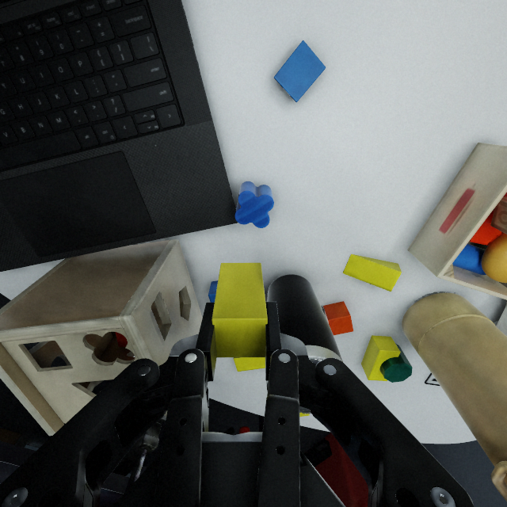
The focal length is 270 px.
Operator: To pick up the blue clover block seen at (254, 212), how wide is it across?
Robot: Around 34 mm.
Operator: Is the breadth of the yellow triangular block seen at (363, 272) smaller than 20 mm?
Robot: Nope.
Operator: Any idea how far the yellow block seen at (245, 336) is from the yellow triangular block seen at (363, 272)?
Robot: Around 244 mm.
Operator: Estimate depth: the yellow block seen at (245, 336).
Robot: Around 145 mm.
